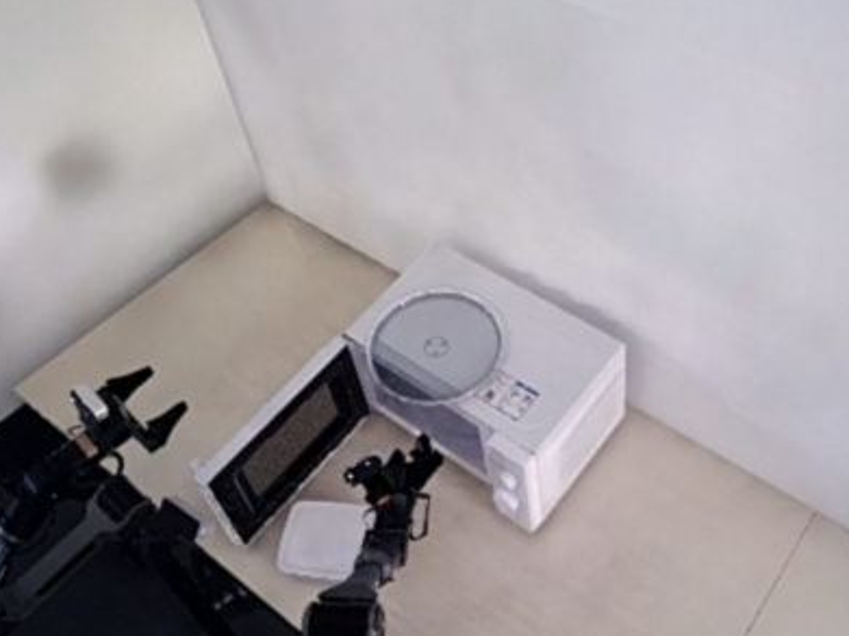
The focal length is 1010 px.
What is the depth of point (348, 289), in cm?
223.0
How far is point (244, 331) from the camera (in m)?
2.182
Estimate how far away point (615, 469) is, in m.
1.872
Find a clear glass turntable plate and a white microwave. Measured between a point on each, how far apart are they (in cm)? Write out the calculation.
Clear glass turntable plate: at (441, 341), depth ≈ 178.3 cm
White microwave: at (569, 400), depth ≈ 168.4 cm
Gap across the image ≈ 23.4 cm
Depth gap = 178.3 - 168.4 = 9.9 cm
Total distance = √(gap across the image² + depth gap²) = √(23.4² + 9.9²) = 25.4 cm
